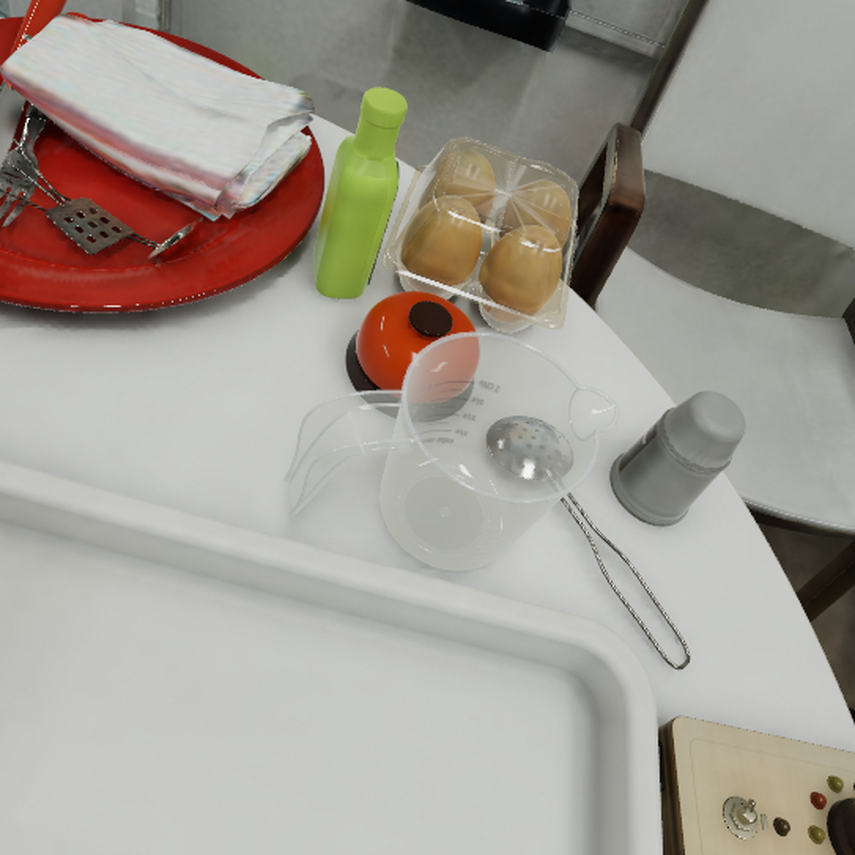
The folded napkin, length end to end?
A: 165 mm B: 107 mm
A: 165 mm
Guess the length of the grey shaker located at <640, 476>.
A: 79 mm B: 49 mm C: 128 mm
A: 79 mm
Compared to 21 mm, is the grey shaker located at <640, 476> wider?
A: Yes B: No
A: Yes
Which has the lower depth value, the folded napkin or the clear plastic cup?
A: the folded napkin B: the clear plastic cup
B: the clear plastic cup
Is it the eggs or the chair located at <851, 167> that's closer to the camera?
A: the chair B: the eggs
B: the eggs
